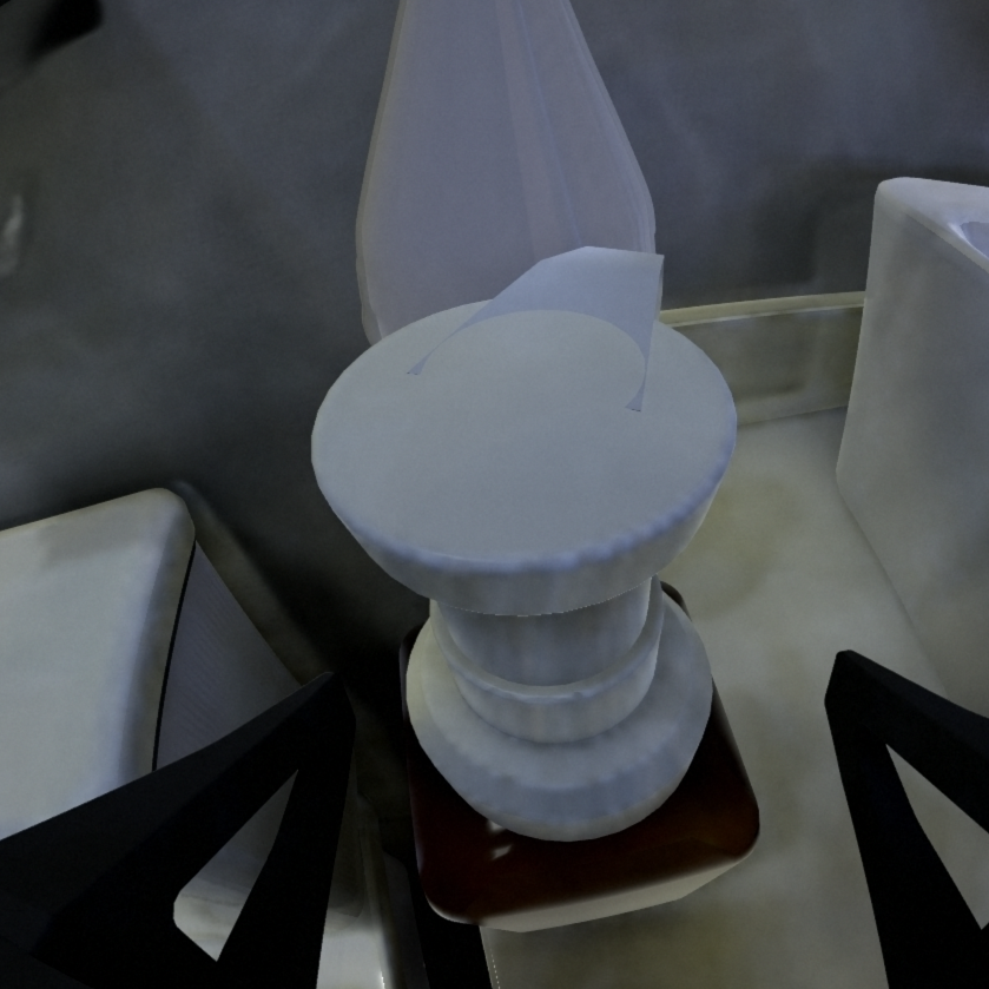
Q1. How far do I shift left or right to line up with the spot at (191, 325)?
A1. Around 6.0 inches to the left.

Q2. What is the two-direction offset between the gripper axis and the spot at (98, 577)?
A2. It's 8.1 inches to the left and 1.6 inches down in the gripper's frame.

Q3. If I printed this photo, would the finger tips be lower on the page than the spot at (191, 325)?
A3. Yes.

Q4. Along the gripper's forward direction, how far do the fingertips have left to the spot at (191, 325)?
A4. 5.0 inches ahead.

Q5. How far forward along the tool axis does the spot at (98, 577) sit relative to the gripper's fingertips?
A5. Still 3.4 inches.

